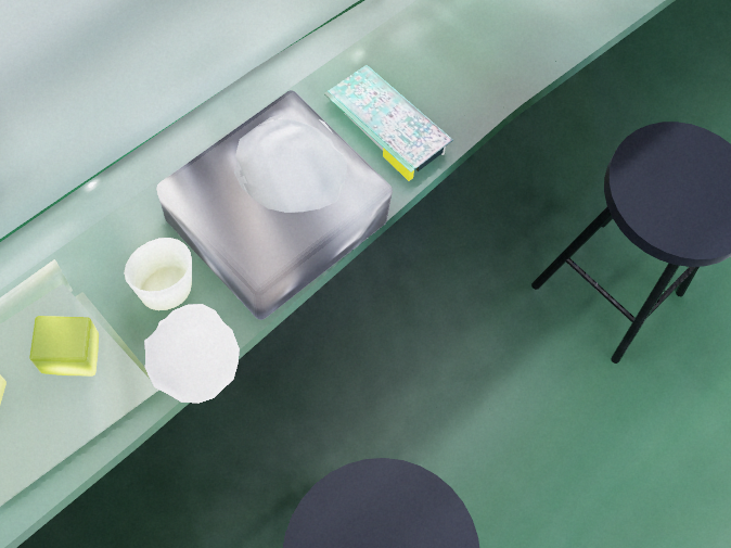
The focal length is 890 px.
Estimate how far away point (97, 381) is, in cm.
95.2
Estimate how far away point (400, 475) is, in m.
1.341
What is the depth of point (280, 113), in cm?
104.6
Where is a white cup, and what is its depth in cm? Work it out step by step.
Location: (155, 266)
Edges: (136, 294), (189, 251)
Apparent size = sqrt((189 - 136)**2 + (294 - 251)**2) = 68 px
Actual size ~ 7.3 cm
Distance from the camera = focal length * actual size / apparent size = 890 * 7.3 / 68 = 95.5 cm
